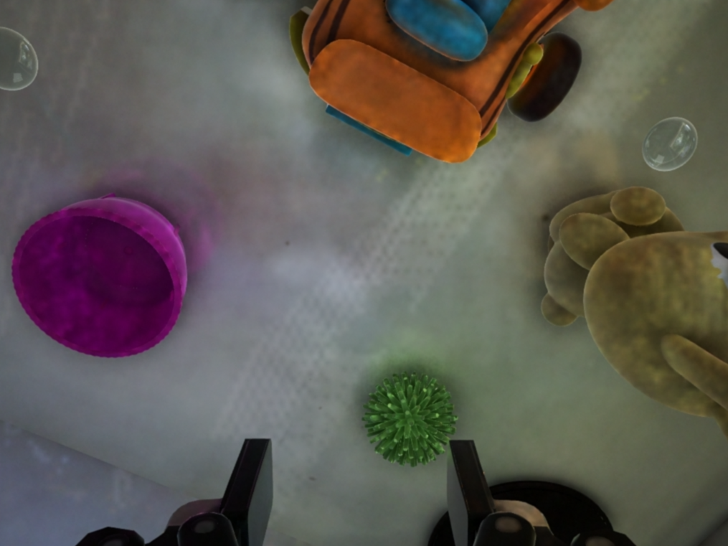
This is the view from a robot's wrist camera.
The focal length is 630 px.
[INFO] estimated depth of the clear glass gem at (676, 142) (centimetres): 23
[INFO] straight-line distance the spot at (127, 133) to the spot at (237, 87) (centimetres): 5
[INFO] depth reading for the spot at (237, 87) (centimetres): 23
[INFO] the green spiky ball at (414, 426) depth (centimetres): 25
